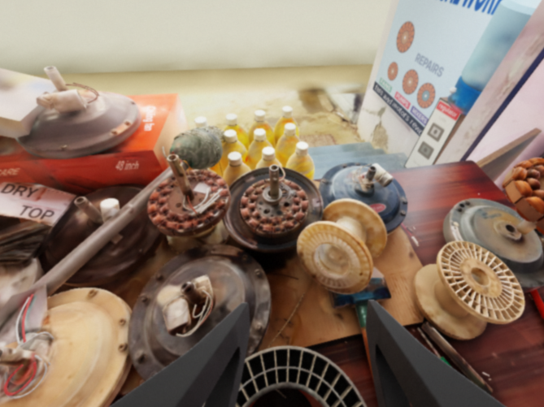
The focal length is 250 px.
Prompt: how far do the fingers have to go forward to get to the cream plastic spool at (332, 247)
In millimeters, please. Just the number.
Response: 280

Prompt: Figure out whether the green headed pole at (112, 229) lies left or right of the hand.
Response: left

Prompt: What forward distance along the tool axis separates the fingertips from the spot at (414, 308)? In millimeters, please. Just the number.
Response: 275

Prompt: Should the TCP slide left or right to align with the cream plastic spool at (332, 247)?
Response: right

